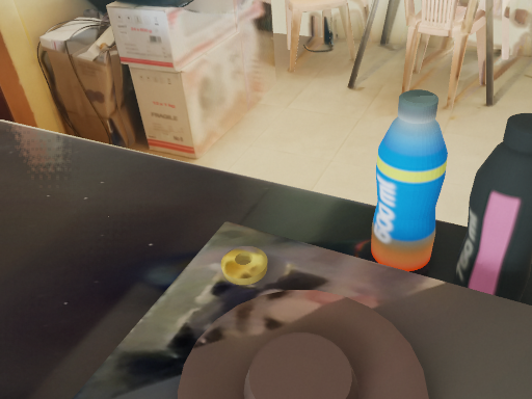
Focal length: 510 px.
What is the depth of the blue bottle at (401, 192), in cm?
49.3
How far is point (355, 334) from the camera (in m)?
0.383
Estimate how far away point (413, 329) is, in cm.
39.4
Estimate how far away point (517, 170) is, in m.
0.409
